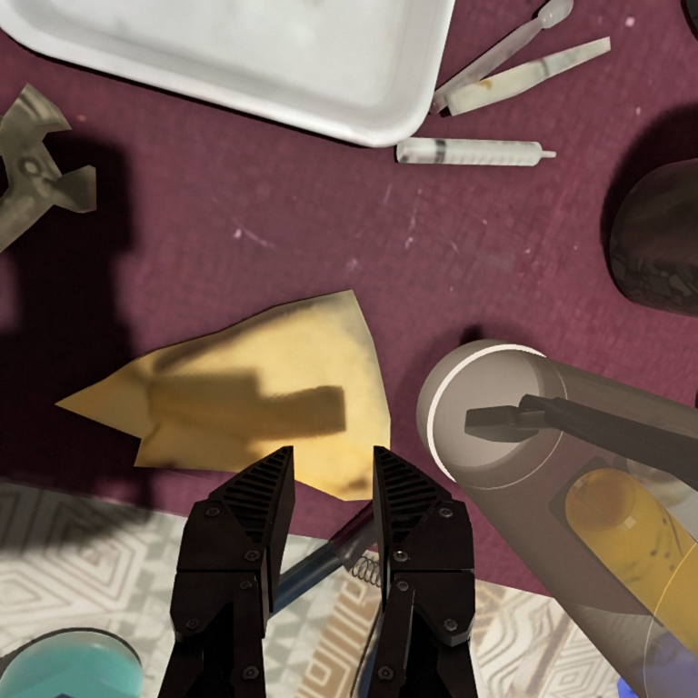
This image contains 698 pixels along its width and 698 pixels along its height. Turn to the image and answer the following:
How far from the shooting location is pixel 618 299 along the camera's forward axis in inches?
13.56

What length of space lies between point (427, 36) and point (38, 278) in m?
0.24

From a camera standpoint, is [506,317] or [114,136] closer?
[114,136]

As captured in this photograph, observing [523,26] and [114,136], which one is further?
[523,26]

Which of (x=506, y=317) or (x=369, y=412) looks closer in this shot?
(x=369, y=412)

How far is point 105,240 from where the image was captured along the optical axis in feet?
0.86

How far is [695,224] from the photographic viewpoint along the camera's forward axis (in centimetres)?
26.5

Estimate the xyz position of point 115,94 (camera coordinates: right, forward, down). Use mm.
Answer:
(-118, 249, -129)

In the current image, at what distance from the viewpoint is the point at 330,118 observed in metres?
0.25

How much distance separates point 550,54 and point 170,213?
0.24 metres

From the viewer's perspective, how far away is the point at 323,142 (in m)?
0.28

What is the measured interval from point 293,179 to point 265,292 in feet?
0.21

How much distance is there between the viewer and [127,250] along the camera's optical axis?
0.875ft

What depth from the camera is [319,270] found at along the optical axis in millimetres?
293

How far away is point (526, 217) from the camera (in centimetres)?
31.5

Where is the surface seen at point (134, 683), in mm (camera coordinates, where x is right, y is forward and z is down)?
(-133, 306, 209)

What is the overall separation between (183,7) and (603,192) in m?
0.27

